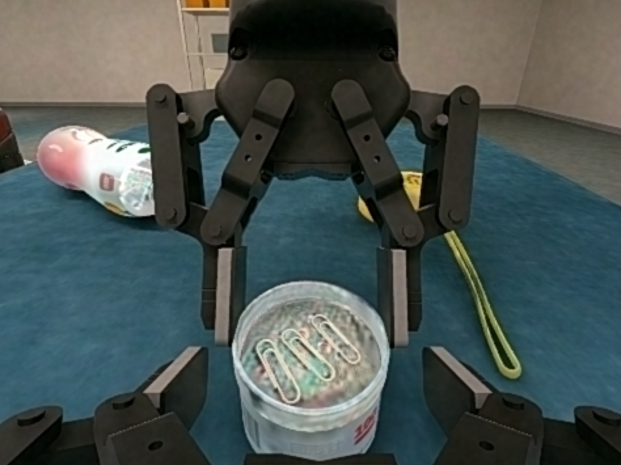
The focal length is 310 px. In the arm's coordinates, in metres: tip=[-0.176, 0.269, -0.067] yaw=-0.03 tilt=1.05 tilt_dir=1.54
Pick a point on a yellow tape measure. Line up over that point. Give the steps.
Yellow tape measure: pixel (501, 366)
Spot straight below the gripper: (314, 395)
Error right in the image ≈ 0.088 m
Error up in the image ≈ 0.013 m
Image right, in the arm's axes = (cos(yaw), sin(yaw)) = (cos(-0.03), sin(-0.03)) = (1.000, -0.030)
Image up, in the arm's axes = (-sin(yaw), cos(yaw)) = (0.030, 1.000)
Move = error right · image right + error up · image up = 0.088 · (1.000, -0.030) + 0.013 · (0.030, 1.000) = (0.088, 0.010) m
Goal = tip + move = (-0.176, 0.269) + (0.088, 0.010) = (-0.088, 0.279) m
Distance to move = √(0.088² + 0.010²) = 0.089 m
Lined up to begin with (within 0.02 m)? 0.089 ≥ 0.02, so no
